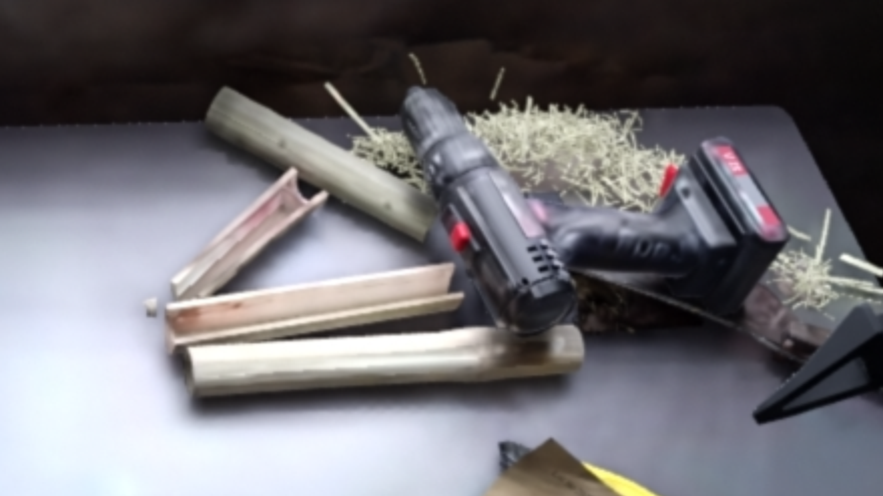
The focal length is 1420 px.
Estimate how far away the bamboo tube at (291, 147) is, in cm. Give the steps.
True size ≈ 17.1 cm
Opposite edges: (210, 105), (433, 220)
Apparent size = √((433 − 210)² + (220 − 105)²) = 251 px
Depth = focal length × true size / apparent size = 1420 × 17.1 / 251 = 96.7 cm
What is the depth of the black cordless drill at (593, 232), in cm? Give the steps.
True size ≈ 22.7 cm
Opposite edges: (437, 206), (772, 263)
Apparent size = √((772 − 437)² + (263 − 206)²) = 340 px
Depth = focal length × true size / apparent size = 1420 × 22.7 / 340 = 94.8 cm
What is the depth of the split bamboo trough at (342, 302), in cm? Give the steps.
True size ≈ 19.4 cm
Opposite edges: (164, 330), (447, 286)
Apparent size = √((447 − 164)² + (330 − 286)²) = 286 px
Depth = focal length × true size / apparent size = 1420 × 19.4 / 286 = 96.3 cm
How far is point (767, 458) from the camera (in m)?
0.949
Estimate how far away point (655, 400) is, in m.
0.954
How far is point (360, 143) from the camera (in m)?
1.019
